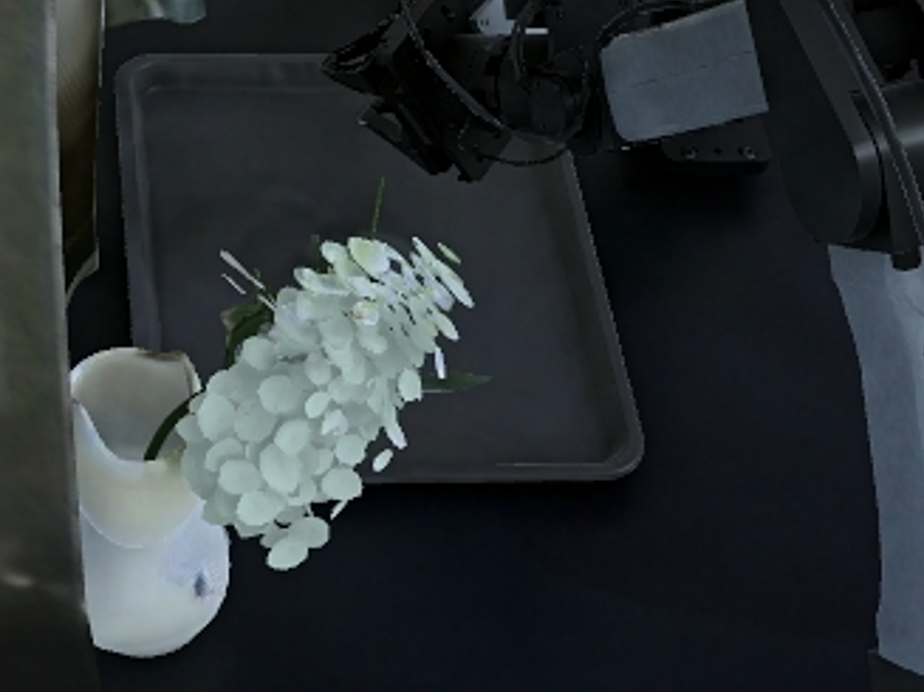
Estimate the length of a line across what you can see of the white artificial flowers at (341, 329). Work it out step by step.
True size ≈ 14.7 cm
Endpoints: (189, 479), (426, 247)
Size in the image = √((426 - 189)² + (479 - 247)²) = 332 px
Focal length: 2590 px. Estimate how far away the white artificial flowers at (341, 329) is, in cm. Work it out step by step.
Distance = focal length × true size / size in the image = 2590 × 14.7 / 332 = 114.7 cm
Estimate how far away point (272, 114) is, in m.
1.643
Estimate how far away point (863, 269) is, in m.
1.125
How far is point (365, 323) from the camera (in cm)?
111.9
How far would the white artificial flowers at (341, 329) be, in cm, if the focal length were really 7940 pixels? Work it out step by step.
Distance = focal length × true size / size in the image = 7940 × 14.7 / 332 = 351.6 cm
